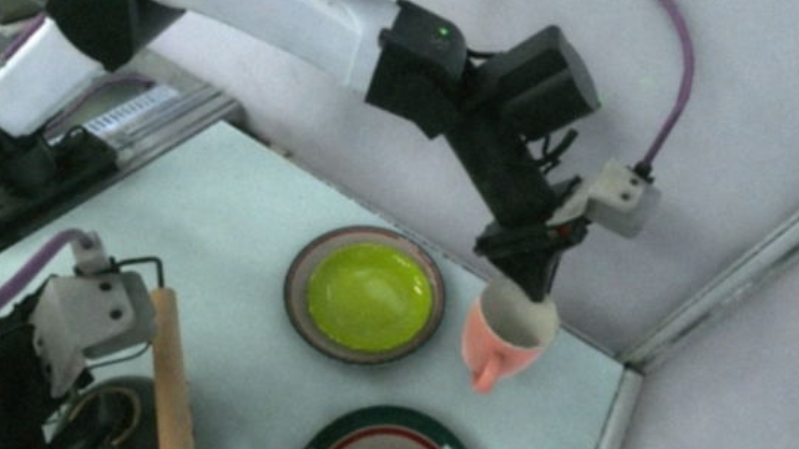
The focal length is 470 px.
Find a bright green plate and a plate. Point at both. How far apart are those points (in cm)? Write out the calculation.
Bright green plate: at (375, 282), depth ≈ 60.3 cm
Plate: at (304, 273), depth ≈ 59.1 cm
Gap in the image plane ≈ 9.0 cm
Depth gap = 60.3 - 59.1 = 1.2 cm
Distance = √(gap in the image plane² + depth gap²) = √(9.0² + 1.2²) = 9.1 cm
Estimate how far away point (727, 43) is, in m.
0.368
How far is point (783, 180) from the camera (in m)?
0.406
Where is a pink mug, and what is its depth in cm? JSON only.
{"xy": [496, 312], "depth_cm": 52.8}
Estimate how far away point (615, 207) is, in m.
0.332
